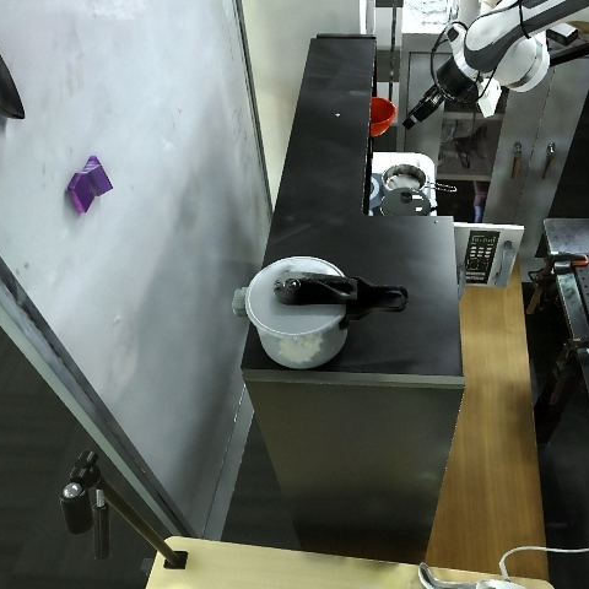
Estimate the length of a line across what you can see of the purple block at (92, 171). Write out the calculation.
Real span ≈ 5.3 cm
Edges: (87, 160), (103, 193)
Span in the image = √((103 − 87)² + (193 − 160)²) = 37 px
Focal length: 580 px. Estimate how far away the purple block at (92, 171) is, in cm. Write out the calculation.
Depth = focal length × real span ÷ span in the image = 580 × 5.3 ÷ 37 = 83.1 cm
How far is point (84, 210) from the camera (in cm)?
83.6
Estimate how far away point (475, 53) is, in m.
1.015
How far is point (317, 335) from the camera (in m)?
0.692
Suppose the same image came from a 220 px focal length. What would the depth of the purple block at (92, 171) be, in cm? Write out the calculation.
Depth = focal length × real span ÷ span in the image = 220 × 5.3 ÷ 37 = 31.5 cm
